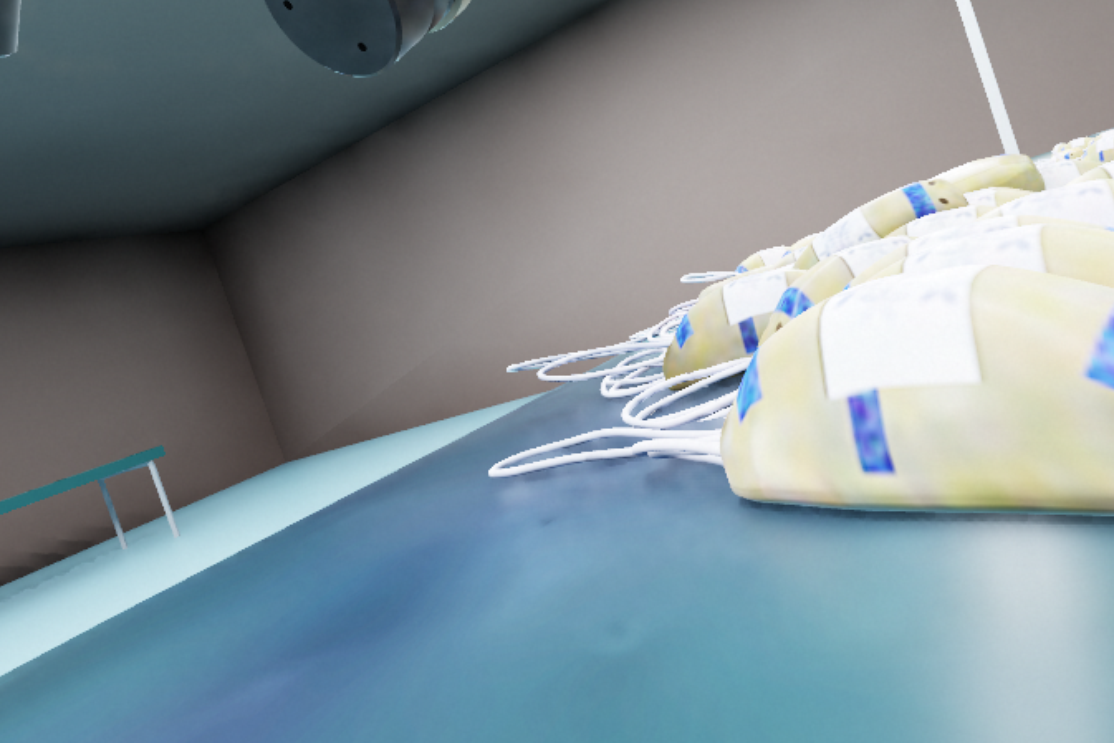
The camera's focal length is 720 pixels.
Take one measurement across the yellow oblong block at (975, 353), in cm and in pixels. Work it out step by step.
Physical size ≈ 3.7 cm
Edge pixels: (972, 512), (978, 264)
Size in the image = √((978 - 972)² + (512 - 264)²) = 248 px
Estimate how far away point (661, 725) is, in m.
0.084
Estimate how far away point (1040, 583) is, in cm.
8.7
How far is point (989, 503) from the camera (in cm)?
10.4
